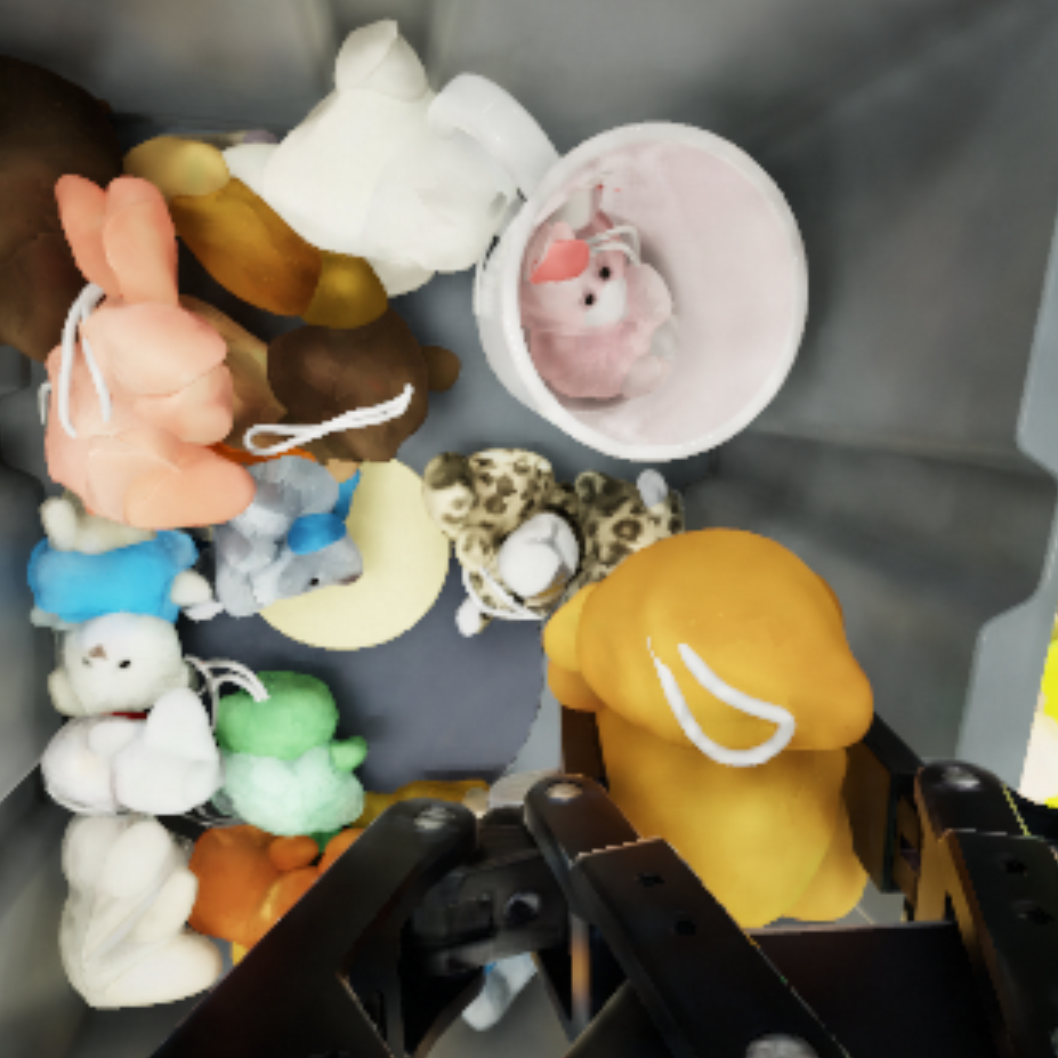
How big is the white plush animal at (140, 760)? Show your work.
Physical size ≈ 5.4 cm
Edges: (48, 787), (215, 739)
Size in the image = sqrt((215 - 48)^2 + (787 - 739)^2) = 174 px
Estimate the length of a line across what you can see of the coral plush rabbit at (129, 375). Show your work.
Physical size ≈ 8.0 cm
Edges: (87, 178), (162, 527)
Size in the image = sqrt((162 - 87)^2 + (527 - 178)^2) = 357 px
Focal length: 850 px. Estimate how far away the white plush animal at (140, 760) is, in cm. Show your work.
Depth = focal length * physical size / size in the image = 850 * 5.4 / 174 = 26.4 cm
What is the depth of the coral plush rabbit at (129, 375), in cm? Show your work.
Depth = focal length * physical size / size in the image = 850 * 8.0 / 357 = 19.0 cm
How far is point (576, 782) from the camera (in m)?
0.125
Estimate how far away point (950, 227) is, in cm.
17.8
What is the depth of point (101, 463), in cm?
19.7
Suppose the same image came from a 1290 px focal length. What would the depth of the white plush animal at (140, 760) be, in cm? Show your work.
Depth = focal length * physical size / size in the image = 1290 * 5.4 / 174 = 40.0 cm
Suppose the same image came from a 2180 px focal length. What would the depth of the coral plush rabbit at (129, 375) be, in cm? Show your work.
Depth = focal length * physical size / size in the image = 2180 * 8.0 / 357 = 48.9 cm
